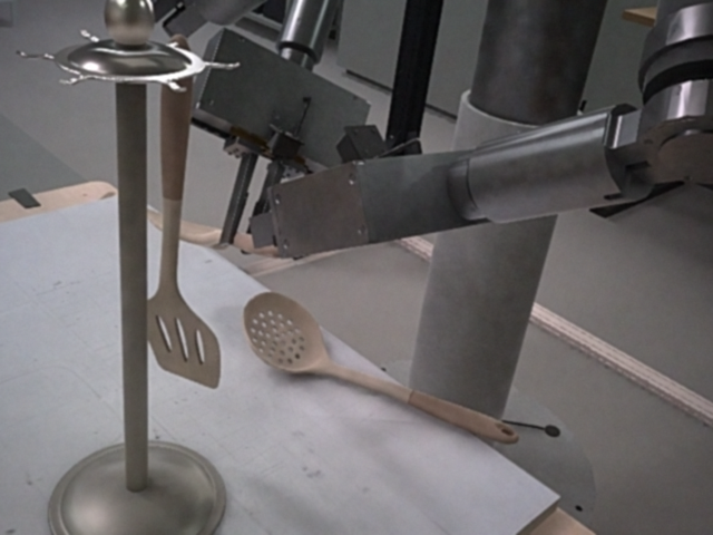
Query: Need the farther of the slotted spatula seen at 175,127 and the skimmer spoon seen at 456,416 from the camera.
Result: The skimmer spoon
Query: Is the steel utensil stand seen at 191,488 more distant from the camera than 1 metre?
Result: No
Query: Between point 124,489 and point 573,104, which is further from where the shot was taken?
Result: Point 573,104
